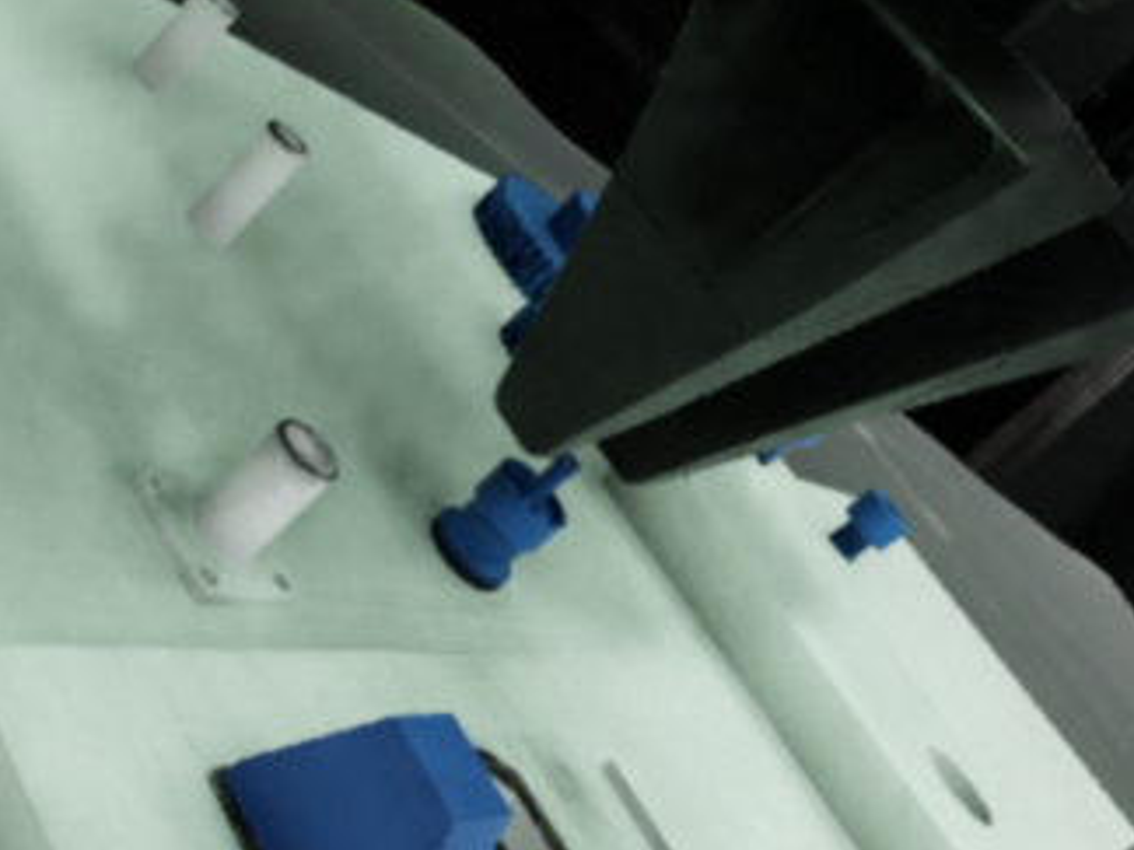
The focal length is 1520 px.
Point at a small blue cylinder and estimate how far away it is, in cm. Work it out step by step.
Location: (509, 505)
Opposite edges: (479, 479), (545, 545)
Size in pixels = √((545 - 479)² + (545 - 479)²) = 93 px
True size ≈ 1.3 cm
Distance from the camera = focal length × true size / size in pixels = 1520 × 1.3 / 93 = 21.2 cm
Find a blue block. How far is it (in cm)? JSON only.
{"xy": [411, 809], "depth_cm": 11.5}
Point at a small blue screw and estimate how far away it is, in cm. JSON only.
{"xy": [880, 515], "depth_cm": 32.8}
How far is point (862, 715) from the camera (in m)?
0.260
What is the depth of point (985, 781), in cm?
29.2
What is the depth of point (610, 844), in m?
0.169
